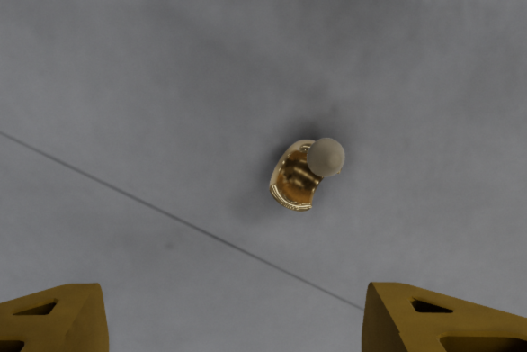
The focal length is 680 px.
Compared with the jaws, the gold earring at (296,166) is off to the right.
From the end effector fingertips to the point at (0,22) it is 2.4 inches.
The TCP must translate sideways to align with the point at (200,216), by 0.3 inches to the left.
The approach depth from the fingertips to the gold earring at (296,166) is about 1.3 inches.
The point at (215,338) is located 2.3 inches from the end effector's fingertips.
